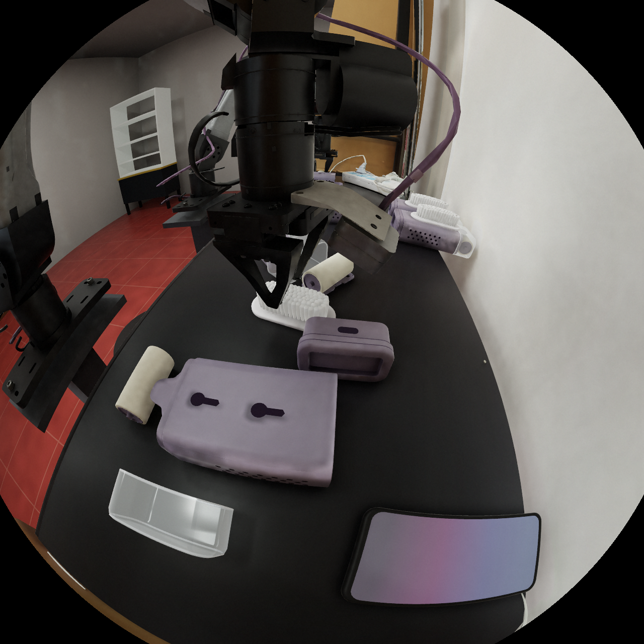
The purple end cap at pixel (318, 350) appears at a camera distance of 18.1 centimeters.
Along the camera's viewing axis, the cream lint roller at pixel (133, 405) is 14.4 centimeters out.
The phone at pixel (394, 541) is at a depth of 10.7 centimeters.
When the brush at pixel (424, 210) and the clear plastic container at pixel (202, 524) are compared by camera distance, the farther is the brush.
